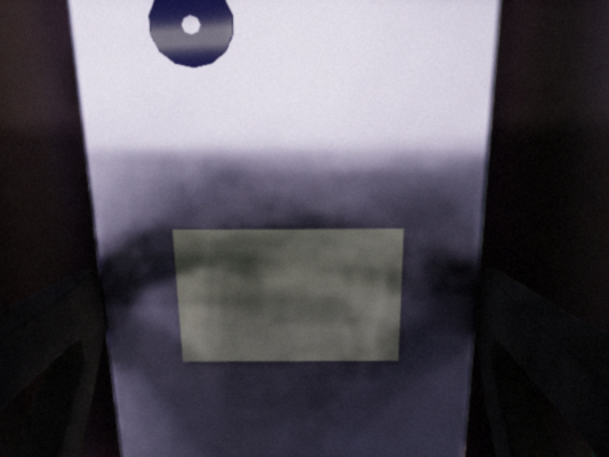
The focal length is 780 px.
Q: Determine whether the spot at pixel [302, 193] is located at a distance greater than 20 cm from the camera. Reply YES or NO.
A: NO
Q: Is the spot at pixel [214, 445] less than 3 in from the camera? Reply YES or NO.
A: NO
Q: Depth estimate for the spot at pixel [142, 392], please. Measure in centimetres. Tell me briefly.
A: The z-distance from the camera to the spot at pixel [142, 392] is 16.2 cm.
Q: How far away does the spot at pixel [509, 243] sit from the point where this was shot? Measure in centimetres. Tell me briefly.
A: The z-distance from the camera to the spot at pixel [509, 243] is 16.0 cm.
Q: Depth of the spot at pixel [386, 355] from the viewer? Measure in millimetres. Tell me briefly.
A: Relative to the camera, the spot at pixel [386, 355] sits at a depth of 158 mm.
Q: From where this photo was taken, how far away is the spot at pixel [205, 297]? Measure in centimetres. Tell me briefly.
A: From the viewpoint of this photo, the spot at pixel [205, 297] is 15.3 cm away.
